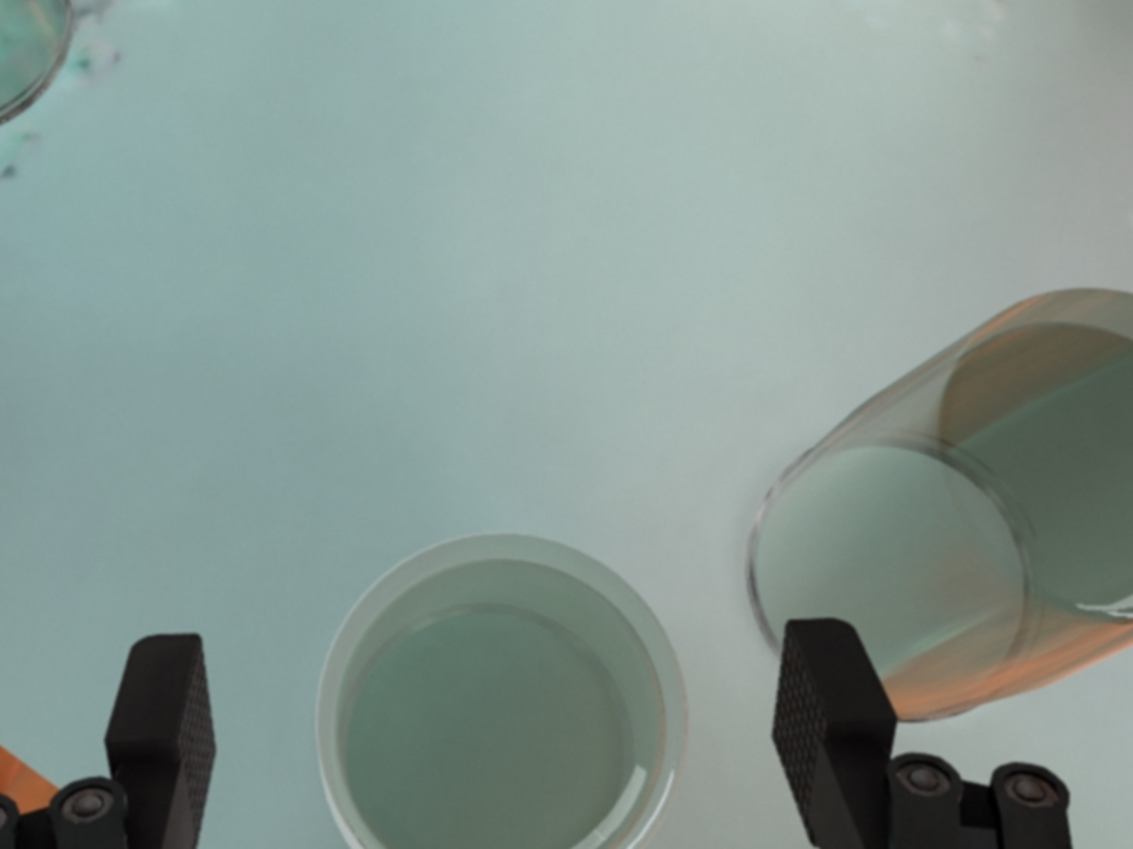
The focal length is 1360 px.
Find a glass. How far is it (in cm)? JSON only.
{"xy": [463, 708], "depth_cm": 18.7}
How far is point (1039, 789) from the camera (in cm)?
13.6
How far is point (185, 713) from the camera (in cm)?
14.8
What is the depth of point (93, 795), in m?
0.137
